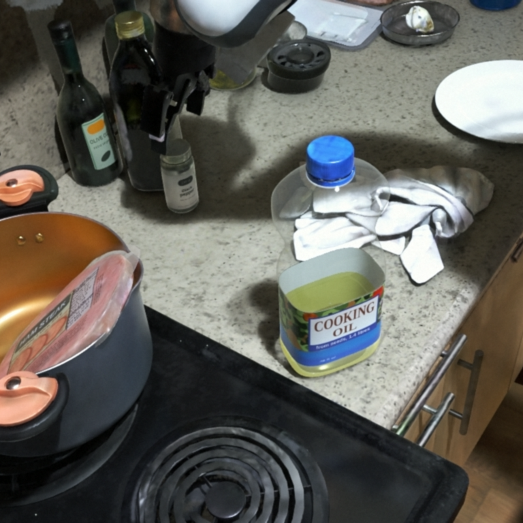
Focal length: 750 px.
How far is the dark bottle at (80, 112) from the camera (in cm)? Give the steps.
Real size ≈ 21.2 cm
Opposite edges: (61, 44), (102, 184)
Size in pixels = √((102 - 61)² + (184 - 44)²) = 146 px
Depth = focal length · real size / size in pixels = 750 · 21.2 / 146 = 108.9 cm
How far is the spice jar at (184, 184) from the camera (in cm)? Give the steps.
Real size ≈ 4.5 cm
Opposite edges: (164, 188), (196, 183)
Size in pixels = √((196 - 164)² + (188 - 183)²) = 32 px
Depth = focal length · real size / size in pixels = 750 · 4.5 / 32 = 105.5 cm
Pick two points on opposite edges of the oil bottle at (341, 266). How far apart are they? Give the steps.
Real size ≈ 10.6 cm
Opposite edges: (276, 271), (386, 263)
Size in pixels = √((386 - 276)² + (271 - 263)²) = 110 px
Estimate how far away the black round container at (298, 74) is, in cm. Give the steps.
Real size ≈ 9.6 cm
Opposite edges: (267, 65), (328, 65)
Size in pixels = 328 - 267 = 61 px
Depth = focal length · real size / size in pixels = 750 · 9.6 / 61 = 118.0 cm
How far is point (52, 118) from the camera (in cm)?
109.1
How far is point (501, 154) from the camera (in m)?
1.05
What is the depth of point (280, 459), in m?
0.69
